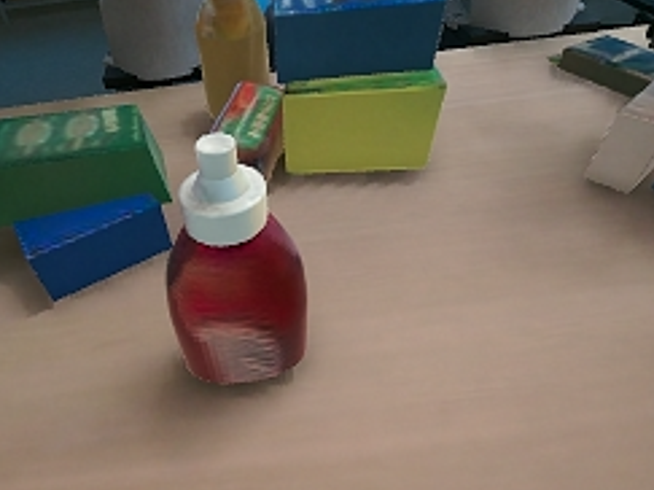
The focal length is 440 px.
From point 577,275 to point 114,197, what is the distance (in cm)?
35.3

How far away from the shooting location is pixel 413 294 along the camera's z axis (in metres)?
0.338

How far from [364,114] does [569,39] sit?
16.64 inches

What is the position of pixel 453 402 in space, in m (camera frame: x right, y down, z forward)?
(0.071, 0.097, 0.276)

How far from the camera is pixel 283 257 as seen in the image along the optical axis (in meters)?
0.220

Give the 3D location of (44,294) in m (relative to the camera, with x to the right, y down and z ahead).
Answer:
(-0.229, 0.040, 0.318)

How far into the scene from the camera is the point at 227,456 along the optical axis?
0.783 feet

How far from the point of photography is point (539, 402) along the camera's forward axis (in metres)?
0.281

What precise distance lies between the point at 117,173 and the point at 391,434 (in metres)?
0.268

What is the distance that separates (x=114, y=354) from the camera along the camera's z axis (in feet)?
0.928

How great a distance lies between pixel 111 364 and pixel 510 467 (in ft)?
0.818

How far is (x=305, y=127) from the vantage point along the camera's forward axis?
1.354 ft

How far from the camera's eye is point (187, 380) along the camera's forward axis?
0.272 metres

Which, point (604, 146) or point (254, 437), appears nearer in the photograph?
point (254, 437)

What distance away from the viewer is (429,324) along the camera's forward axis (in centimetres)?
31.9

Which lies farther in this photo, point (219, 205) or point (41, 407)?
point (41, 407)

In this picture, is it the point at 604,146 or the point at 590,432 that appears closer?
the point at 590,432

